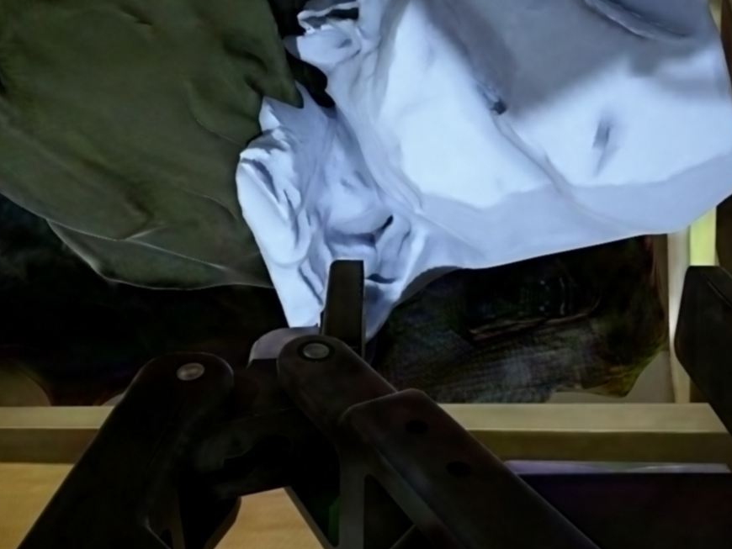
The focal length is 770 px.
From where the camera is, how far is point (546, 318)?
0.48 metres

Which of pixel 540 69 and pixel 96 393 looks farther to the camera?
pixel 96 393

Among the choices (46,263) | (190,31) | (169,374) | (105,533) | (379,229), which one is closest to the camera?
(105,533)

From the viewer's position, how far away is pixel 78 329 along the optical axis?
625mm

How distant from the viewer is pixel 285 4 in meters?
0.40

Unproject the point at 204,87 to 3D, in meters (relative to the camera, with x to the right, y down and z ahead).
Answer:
(-0.079, -0.092, 0.373)

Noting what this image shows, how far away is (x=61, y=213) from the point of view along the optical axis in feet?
1.34

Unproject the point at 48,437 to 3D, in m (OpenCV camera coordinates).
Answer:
(-0.219, 0.112, 0.529)

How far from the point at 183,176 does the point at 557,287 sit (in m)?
0.24

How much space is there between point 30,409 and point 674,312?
0.46 m

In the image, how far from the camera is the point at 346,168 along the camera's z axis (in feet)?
1.43

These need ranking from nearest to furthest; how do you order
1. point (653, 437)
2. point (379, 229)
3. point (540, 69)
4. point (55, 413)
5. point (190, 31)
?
point (540, 69)
point (190, 31)
point (653, 437)
point (379, 229)
point (55, 413)

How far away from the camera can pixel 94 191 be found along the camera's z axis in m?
0.40

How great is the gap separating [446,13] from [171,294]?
0.33 meters

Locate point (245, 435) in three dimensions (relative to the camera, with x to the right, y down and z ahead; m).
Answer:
(-0.018, 0.024, 0.115)

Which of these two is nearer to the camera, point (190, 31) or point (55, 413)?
point (190, 31)

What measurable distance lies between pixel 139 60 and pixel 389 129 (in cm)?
12.3

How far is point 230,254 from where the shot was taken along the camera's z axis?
1.480ft

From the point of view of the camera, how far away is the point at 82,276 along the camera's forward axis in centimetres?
59.4

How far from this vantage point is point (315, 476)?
12.3cm

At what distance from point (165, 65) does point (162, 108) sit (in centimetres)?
2.6

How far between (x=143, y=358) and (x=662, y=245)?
1.376 ft
